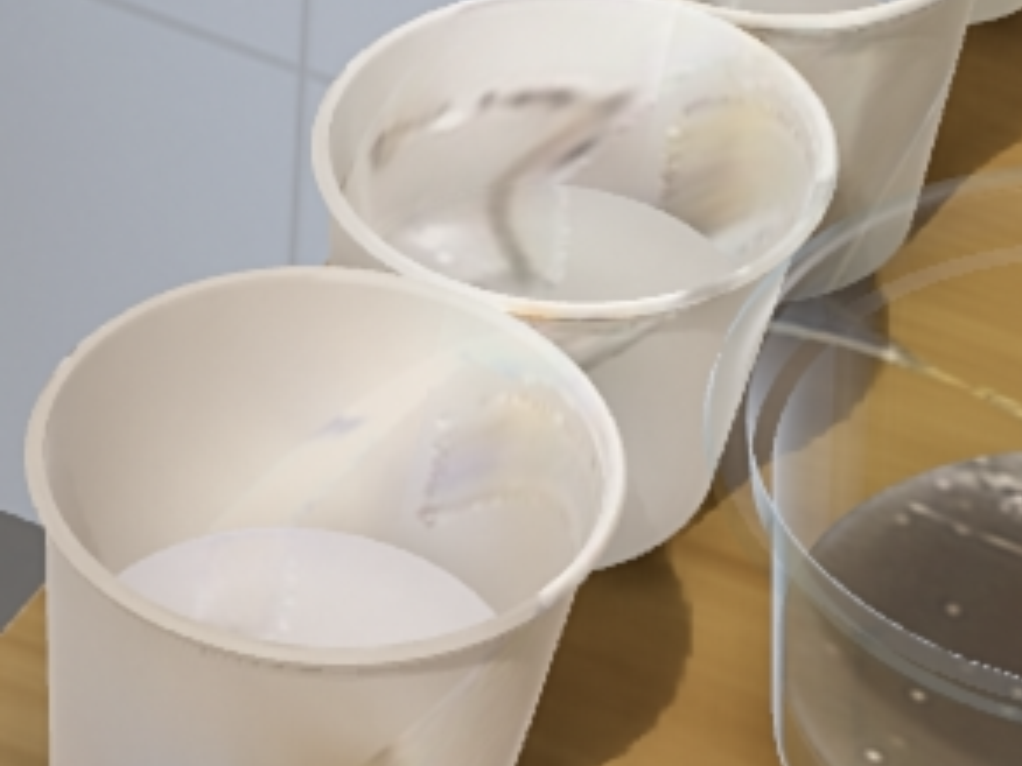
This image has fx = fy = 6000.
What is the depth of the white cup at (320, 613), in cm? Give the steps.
True span: about 6.0 cm
Edge pixels: (49, 634), (573, 595)
Span in the image = sqrt((573 - 49)^2 + (634 - 595)^2) = 525 px
Distance = focal length * true span / span in the image = 6000 * 6.0 / 525 = 68.6 cm
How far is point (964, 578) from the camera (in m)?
0.729
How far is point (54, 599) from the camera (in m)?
0.673
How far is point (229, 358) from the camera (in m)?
0.700
